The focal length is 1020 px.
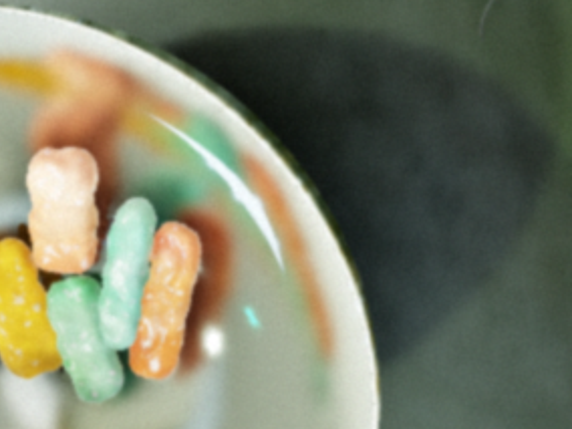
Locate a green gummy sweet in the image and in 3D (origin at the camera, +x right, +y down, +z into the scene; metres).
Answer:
[119, 307], at (-0.034, 0.019, 0.212)

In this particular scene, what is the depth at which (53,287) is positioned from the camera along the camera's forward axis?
0.710 feet

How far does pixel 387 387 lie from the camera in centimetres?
21.9

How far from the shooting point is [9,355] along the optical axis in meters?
0.215

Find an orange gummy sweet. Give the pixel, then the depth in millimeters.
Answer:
(160, 351), 212 millimeters

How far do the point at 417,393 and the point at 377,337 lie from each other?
0.61 inches

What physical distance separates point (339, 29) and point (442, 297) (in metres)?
0.059

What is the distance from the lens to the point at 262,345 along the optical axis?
8.16 inches

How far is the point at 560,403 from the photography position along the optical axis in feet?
0.703

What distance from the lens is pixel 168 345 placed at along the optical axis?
0.212m

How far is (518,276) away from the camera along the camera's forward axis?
20.9cm

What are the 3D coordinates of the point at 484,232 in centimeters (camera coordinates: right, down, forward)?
(4.1, 0.4, 20.8)

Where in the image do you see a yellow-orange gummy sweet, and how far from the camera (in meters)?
(21, 317), 0.214 meters

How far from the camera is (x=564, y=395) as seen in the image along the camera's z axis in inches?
8.42

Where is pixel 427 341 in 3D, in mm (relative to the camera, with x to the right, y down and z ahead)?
(30, 27, 215)

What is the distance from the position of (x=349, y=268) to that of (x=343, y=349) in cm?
3.7
